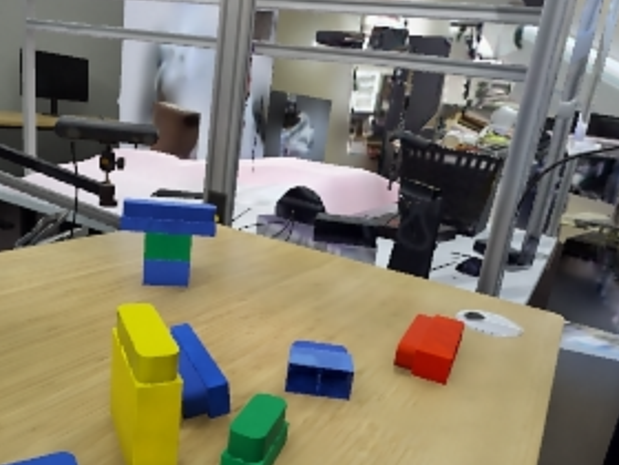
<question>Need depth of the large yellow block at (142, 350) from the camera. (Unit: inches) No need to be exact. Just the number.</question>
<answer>13</answer>
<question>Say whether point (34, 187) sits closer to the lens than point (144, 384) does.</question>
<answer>No.</answer>
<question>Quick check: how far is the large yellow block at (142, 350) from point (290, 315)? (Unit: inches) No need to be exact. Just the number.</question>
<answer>14</answer>
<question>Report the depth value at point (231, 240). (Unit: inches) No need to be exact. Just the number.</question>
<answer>40</answer>
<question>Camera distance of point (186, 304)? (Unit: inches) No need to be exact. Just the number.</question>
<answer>27</answer>
